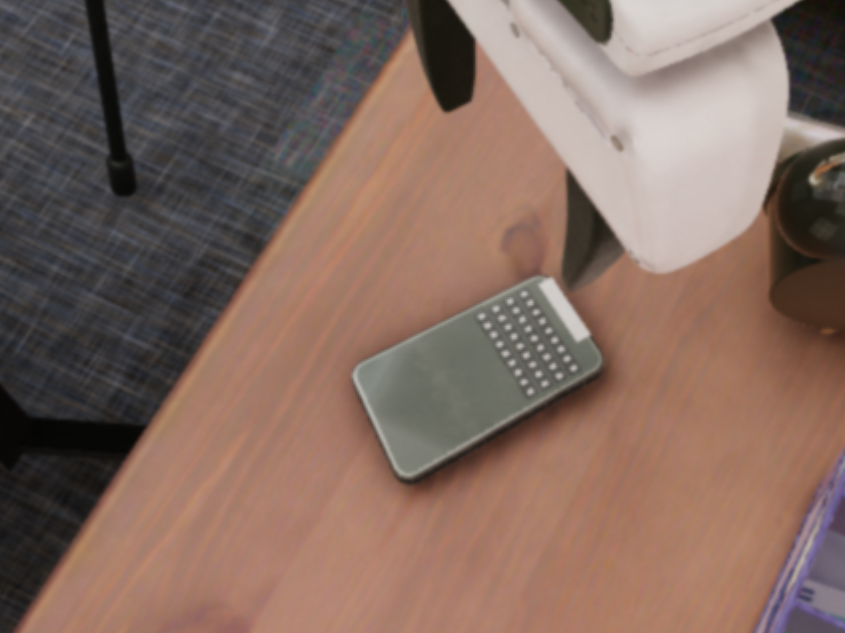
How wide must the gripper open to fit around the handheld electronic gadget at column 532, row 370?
58 mm.
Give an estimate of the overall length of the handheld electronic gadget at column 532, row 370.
103 mm.
